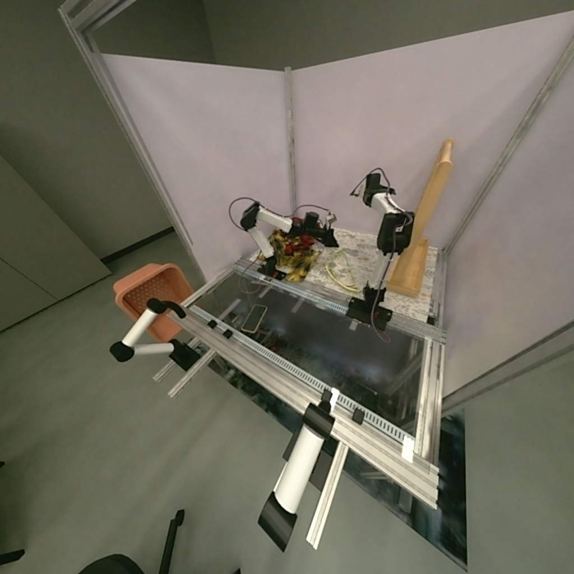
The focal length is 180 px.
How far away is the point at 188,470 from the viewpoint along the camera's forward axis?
1106 millimetres

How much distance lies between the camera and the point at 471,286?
741 mm

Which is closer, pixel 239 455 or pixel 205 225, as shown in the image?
pixel 205 225

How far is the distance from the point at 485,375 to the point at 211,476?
143.7 cm

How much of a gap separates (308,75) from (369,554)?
2.524 meters

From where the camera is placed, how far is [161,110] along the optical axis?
28.16 inches

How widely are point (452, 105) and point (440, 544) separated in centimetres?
207.4

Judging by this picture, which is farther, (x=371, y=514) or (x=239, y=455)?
(x=239, y=455)

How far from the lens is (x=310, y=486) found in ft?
3.350

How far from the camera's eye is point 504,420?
1.160m

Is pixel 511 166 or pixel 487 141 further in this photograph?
pixel 487 141

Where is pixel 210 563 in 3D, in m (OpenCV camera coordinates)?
(-0.361, 1.303, 0.869)

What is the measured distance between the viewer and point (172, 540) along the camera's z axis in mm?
866

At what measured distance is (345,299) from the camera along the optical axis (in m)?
0.987

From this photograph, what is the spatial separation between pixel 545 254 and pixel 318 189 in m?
1.320

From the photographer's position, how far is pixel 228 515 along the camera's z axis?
96.7 cm

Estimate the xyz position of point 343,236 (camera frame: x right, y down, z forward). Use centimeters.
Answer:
(45.1, -40.2, 145.9)
